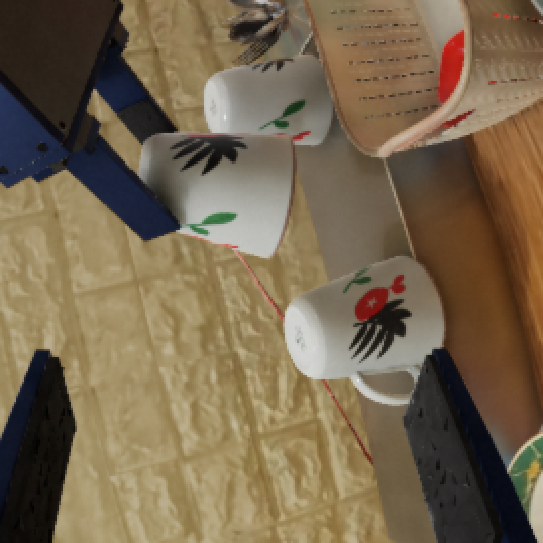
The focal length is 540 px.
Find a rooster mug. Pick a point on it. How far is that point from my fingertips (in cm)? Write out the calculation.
Where the fingertips would meet: at (244, 393), depth ≈ 13.1 cm
Rooster mug: at (261, 170), depth ≈ 31.2 cm
Forward = object depth - fingertip depth = 31.2 - 13.1 = 18.1 cm
Right of the fingertips ≈ 2.1 cm
Down from the fingertips ≈ -10.3 cm
Distance = √(forward² + right² + down²) = √(18.1² + 2.1² + (-10.3)²) = 20.9 cm
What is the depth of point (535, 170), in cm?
33.1
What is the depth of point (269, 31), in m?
0.455
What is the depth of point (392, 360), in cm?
34.3
